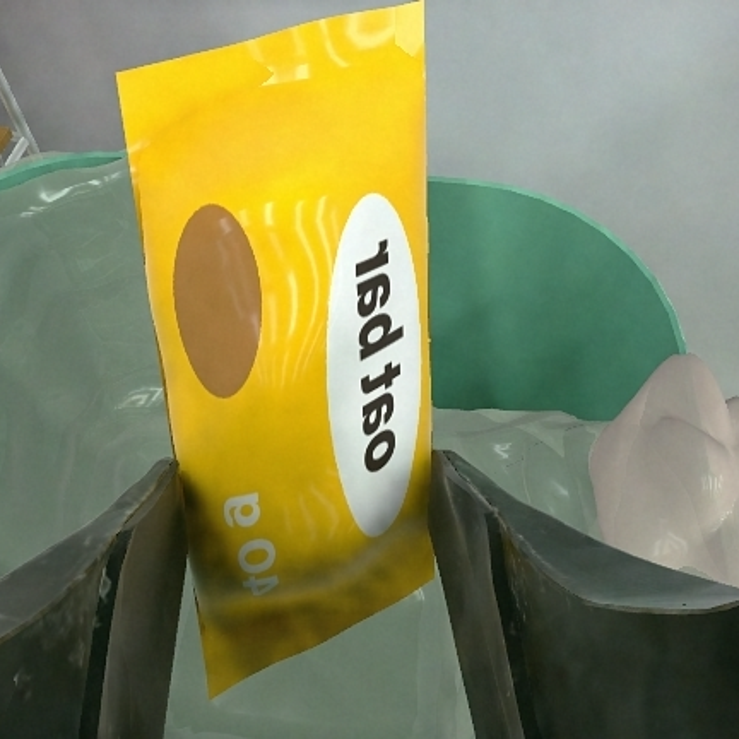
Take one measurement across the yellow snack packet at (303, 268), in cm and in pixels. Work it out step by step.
Physical size ≈ 12.4 cm
Opposite edges: (269, 34), (356, 624)
Size in the image = √((356 − 269)² + (624 − 34)²) = 596 px
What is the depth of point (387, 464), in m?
0.132
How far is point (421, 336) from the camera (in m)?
0.135
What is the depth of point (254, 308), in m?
0.118
